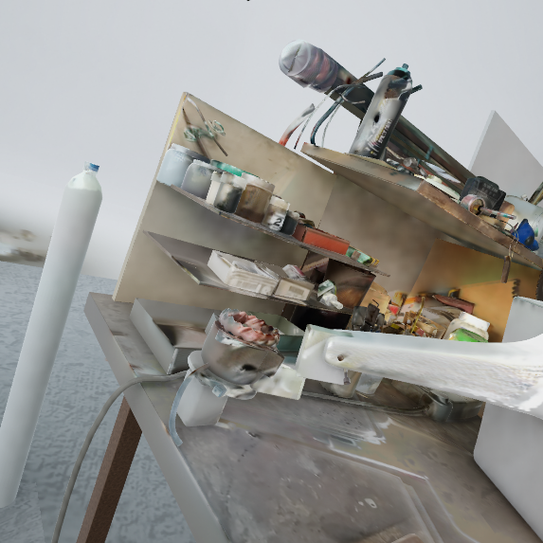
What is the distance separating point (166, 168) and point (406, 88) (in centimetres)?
48.4

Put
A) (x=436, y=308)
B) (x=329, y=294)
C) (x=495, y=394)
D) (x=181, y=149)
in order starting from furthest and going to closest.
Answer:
(x=436, y=308)
(x=329, y=294)
(x=181, y=149)
(x=495, y=394)

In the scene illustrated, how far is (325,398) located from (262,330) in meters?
0.215

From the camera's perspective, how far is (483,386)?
40.6cm

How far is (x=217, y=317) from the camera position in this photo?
0.428m

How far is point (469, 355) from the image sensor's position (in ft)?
1.320

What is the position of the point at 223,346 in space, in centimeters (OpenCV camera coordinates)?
(-4.8, 7.4, 38.5)

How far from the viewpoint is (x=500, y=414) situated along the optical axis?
531 millimetres

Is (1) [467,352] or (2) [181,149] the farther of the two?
(2) [181,149]

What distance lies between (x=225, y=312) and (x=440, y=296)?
3.017 feet

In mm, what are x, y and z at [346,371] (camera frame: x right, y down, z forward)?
(77, 103, 403)

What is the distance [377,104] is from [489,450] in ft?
2.036

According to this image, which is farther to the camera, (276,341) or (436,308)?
(436,308)

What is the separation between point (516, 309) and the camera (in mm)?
522

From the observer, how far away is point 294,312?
0.857 m

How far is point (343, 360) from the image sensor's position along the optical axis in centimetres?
40.0

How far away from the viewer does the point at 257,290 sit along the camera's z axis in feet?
1.731

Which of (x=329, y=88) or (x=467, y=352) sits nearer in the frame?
(x=467, y=352)

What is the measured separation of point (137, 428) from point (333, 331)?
1.627ft

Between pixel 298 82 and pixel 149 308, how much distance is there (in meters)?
0.504

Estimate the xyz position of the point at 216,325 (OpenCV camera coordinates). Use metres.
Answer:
(-0.057, 0.056, 0.403)

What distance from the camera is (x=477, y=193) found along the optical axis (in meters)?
0.991

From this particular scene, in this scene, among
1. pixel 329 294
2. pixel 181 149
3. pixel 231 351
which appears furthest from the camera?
pixel 329 294
